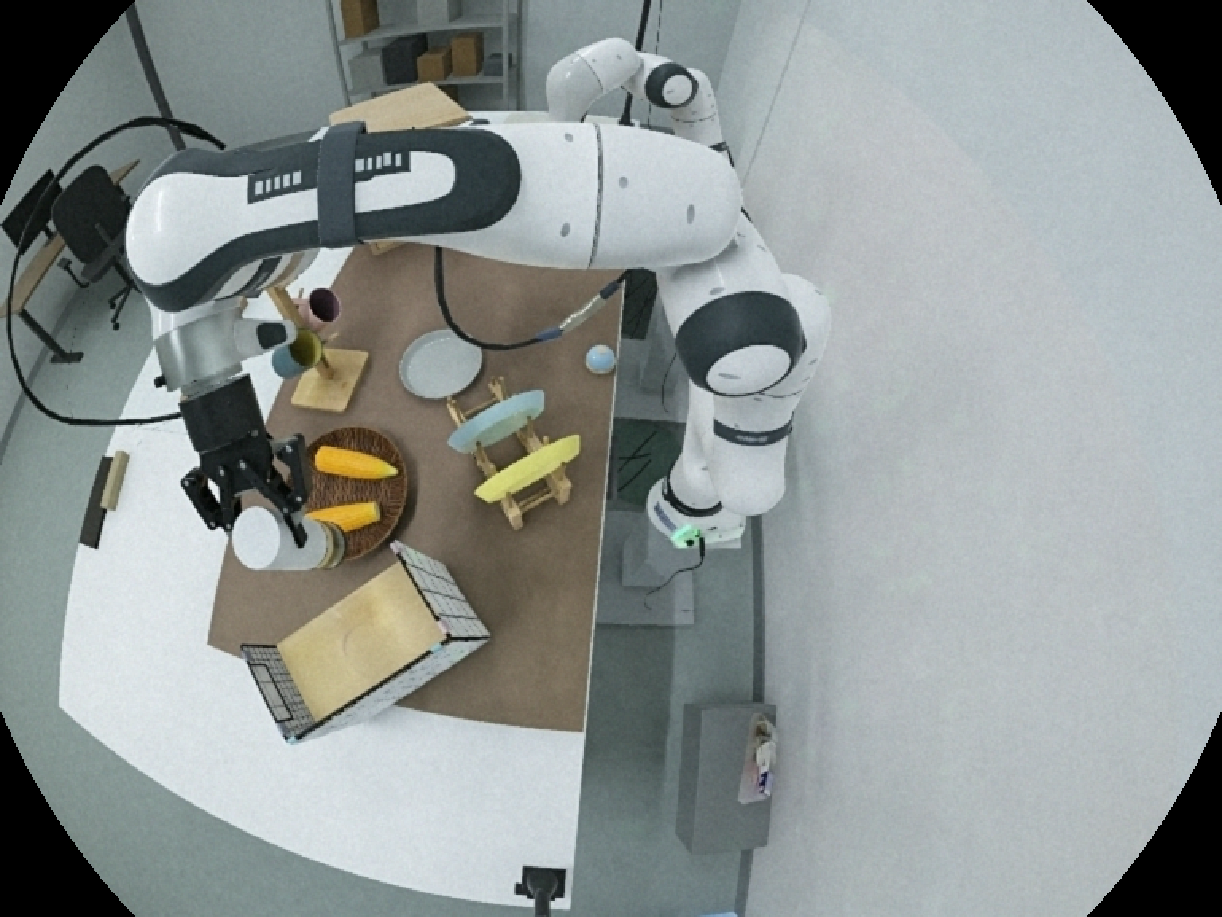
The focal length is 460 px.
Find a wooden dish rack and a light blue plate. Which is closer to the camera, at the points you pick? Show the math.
Wooden dish rack: pixel (562, 494), depth ≈ 79.0 cm
Light blue plate: pixel (529, 403), depth ≈ 70.0 cm
Compare the depths: 70.0 < 79.0
Closer: light blue plate
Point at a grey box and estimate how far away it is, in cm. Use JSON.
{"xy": [734, 803], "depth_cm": 106.2}
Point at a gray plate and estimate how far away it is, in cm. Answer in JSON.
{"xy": [449, 365], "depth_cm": 93.3}
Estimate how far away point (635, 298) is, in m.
2.08
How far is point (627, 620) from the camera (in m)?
1.45
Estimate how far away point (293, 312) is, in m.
0.68
